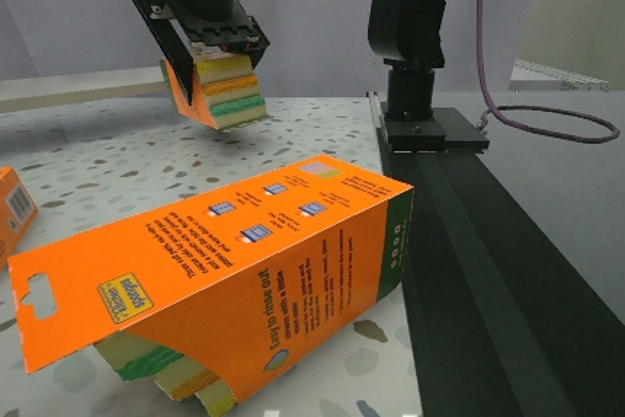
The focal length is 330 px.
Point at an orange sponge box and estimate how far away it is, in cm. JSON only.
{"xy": [228, 270], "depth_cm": 11.6}
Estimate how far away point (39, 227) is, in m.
0.274
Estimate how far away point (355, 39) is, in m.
0.692
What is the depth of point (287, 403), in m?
0.146
